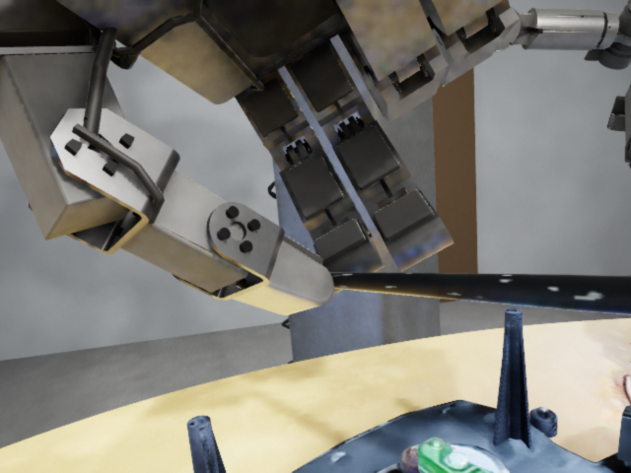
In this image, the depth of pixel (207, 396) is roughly 9.8 inches.
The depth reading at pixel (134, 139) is 5.2 inches.
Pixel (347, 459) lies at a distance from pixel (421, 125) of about 15.8 inches.
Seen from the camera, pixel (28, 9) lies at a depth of 5.2 inches.
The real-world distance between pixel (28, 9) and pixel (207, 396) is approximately 7.5 inches.
